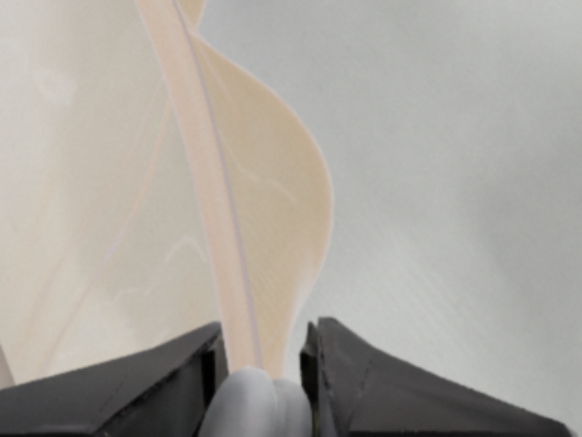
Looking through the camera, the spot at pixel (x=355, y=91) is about 26 cm away.
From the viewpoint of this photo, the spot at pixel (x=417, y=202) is 24 cm away.
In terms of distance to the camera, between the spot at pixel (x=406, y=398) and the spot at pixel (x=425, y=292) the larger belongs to the spot at pixel (x=425, y=292).
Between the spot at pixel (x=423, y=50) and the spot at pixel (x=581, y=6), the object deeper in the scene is the spot at pixel (x=423, y=50).
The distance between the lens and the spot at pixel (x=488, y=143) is 22 cm.
